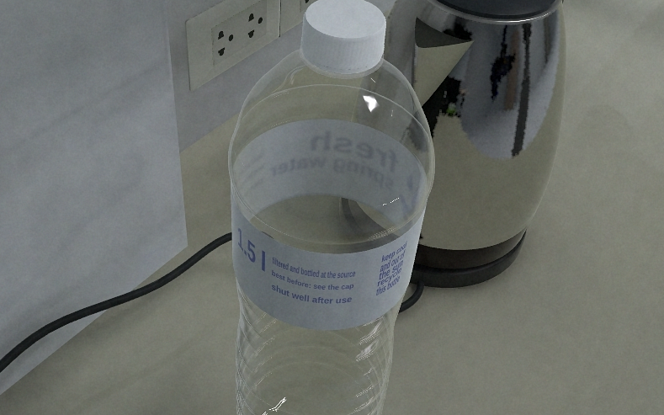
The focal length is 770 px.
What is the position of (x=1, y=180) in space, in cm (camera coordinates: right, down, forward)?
(-18.3, -1.5, 42.6)

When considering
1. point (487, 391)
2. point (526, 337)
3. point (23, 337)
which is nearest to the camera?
point (23, 337)

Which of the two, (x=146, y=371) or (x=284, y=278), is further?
(x=146, y=371)

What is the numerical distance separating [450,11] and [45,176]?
265 mm

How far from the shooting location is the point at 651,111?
2.606 feet

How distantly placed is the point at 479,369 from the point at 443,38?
9.33 inches

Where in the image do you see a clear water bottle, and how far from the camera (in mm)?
[326,226], 298 mm

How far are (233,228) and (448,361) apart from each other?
269 millimetres

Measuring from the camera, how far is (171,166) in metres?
0.55

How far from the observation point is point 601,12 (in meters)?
0.93

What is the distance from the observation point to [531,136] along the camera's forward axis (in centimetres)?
51.9

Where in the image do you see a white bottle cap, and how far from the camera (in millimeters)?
(346,27), 278 millimeters

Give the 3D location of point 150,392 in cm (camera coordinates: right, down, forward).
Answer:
(-12.3, 12.5, 52.4)

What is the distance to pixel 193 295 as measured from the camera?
585 millimetres

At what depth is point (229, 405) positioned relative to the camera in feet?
1.71

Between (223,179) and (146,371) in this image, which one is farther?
(223,179)

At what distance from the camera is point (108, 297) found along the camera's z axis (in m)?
0.56

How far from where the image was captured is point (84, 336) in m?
0.55

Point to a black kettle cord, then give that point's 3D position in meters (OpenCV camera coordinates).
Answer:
(54, 325), at (-0.177, 0.075, 0.493)

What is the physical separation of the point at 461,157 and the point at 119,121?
0.22m
